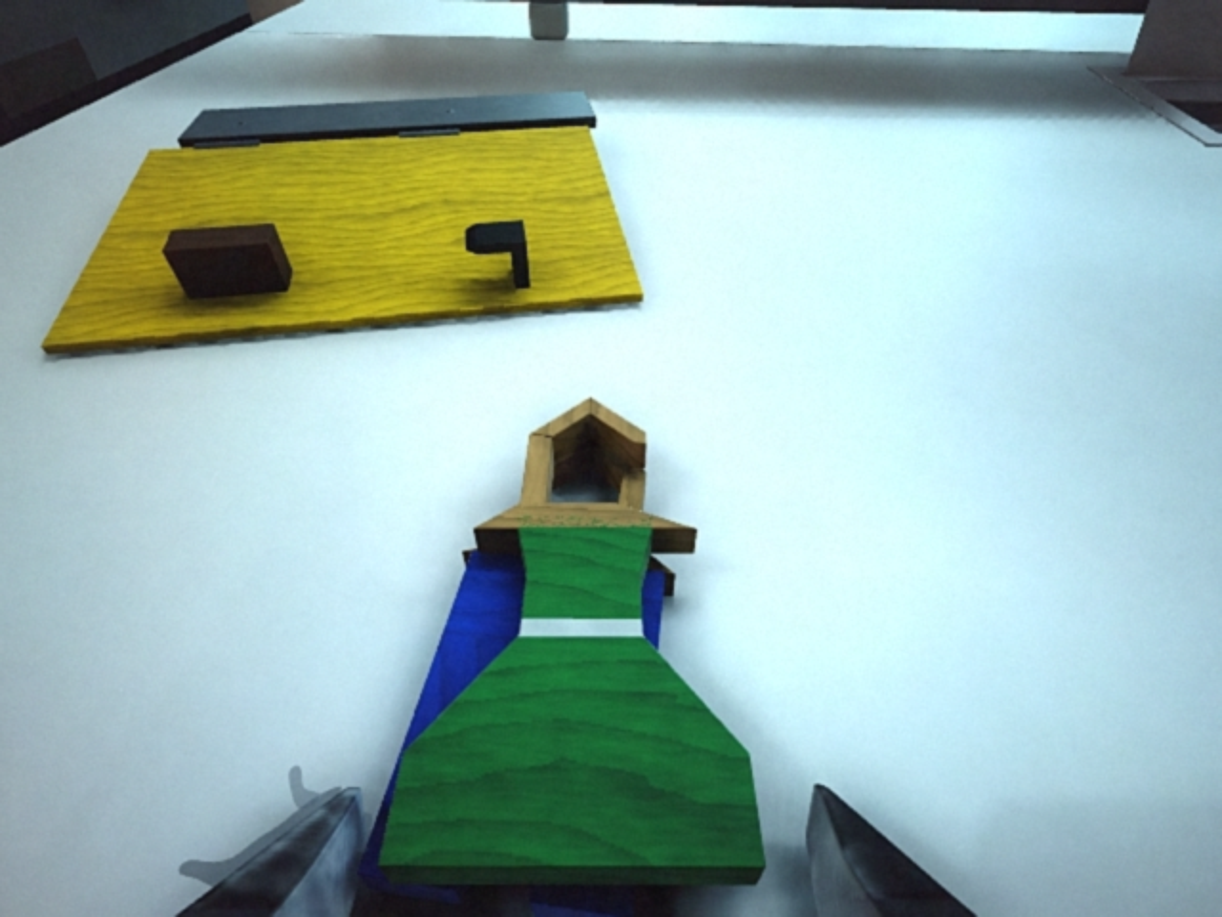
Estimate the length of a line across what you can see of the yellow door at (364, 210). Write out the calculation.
Actual span ≈ 15.5 cm
Edge pixels: (103, 234), (608, 189)
Span in pixels = sqrt((608 - 103)^2 + (234 - 189)^2) = 507 px
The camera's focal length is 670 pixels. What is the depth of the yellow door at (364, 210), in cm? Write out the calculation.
Distance = focal length * actual span / span in pixels = 670 * 15.5 / 507 = 20.5 cm
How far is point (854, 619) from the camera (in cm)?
11.6
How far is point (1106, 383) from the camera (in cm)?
16.5
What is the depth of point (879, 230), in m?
0.225
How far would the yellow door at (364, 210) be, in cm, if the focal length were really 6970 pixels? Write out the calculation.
Distance = focal length * actual span / span in pixels = 6970 * 15.5 / 507 = 213.1 cm
